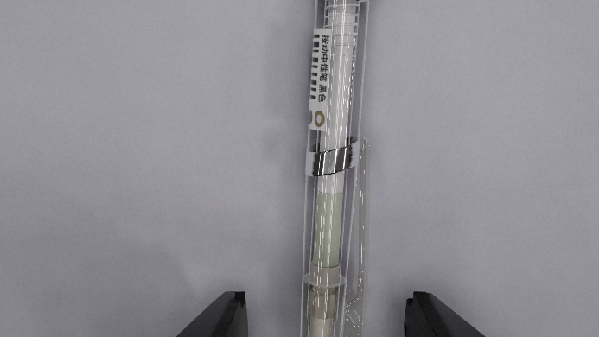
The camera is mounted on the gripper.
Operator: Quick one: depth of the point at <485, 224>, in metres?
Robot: around 0.135 m
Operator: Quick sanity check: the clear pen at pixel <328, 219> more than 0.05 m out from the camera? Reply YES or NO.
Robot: YES
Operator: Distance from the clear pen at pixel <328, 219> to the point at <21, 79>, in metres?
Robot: around 0.078 m
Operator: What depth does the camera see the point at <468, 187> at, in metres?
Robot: around 0.134 m
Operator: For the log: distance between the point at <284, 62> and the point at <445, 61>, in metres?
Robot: around 0.037 m
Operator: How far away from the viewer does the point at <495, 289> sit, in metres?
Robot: around 0.138 m
